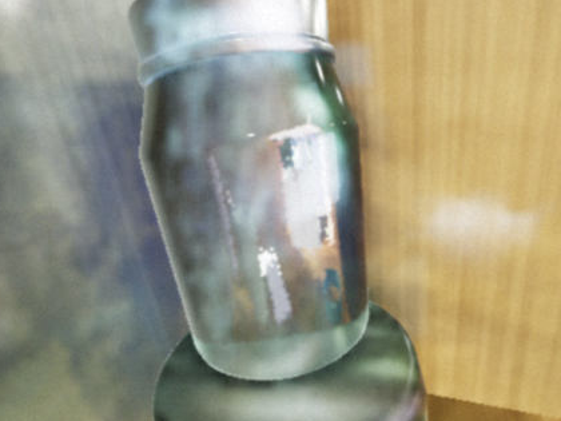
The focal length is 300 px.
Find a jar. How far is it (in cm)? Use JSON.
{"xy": [202, 48], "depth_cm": 6.5}
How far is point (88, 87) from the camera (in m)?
0.110
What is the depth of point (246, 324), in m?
0.083
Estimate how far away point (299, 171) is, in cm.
7.1
